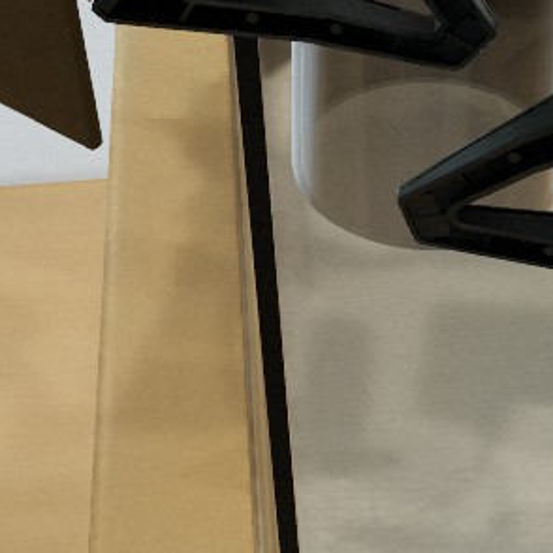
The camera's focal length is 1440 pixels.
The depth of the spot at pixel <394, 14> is 304 millimeters.
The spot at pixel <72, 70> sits 217 millimeters from the camera.
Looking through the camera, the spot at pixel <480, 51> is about 307 millimeters away.
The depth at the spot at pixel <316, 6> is 298 millimeters.
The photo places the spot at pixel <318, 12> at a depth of 296 millimeters.
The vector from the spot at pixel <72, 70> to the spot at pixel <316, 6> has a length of 93 millimeters.
